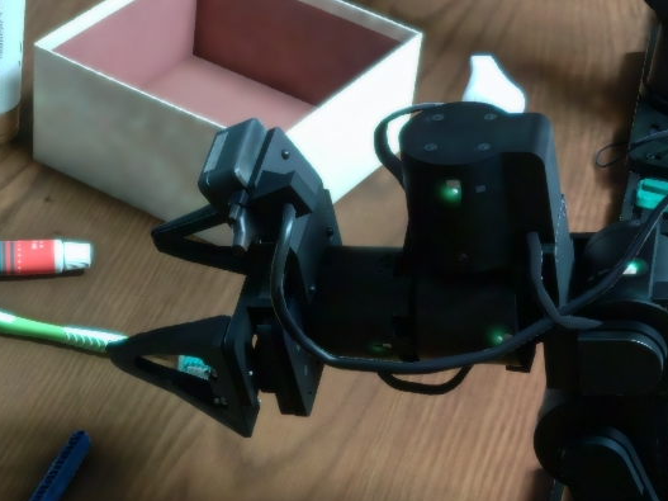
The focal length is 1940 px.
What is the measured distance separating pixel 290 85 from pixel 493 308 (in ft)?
1.763

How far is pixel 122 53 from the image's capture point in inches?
54.12

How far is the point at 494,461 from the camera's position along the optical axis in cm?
112.7

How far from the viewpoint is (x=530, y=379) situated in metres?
1.190

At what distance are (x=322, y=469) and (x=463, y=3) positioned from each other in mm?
576

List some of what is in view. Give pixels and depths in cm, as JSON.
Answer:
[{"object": "blue razor", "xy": [58, 477], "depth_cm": 106.2}]

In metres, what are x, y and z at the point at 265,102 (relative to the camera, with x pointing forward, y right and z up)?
(1.416, -0.050, 0.108)

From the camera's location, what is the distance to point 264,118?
1397 mm

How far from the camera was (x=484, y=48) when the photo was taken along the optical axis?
1.513 m

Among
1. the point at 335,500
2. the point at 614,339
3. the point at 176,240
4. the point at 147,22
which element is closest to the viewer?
the point at 614,339

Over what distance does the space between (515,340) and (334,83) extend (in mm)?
539

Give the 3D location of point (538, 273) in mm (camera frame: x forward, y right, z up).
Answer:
(886, 92, -10)

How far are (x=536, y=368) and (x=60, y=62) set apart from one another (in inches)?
14.51

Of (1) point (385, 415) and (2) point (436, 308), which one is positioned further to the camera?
(1) point (385, 415)

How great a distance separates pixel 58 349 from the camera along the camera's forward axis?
1.168 metres

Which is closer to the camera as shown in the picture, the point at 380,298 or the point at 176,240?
the point at 380,298

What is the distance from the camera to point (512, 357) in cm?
92.6

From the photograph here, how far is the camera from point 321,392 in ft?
3.807
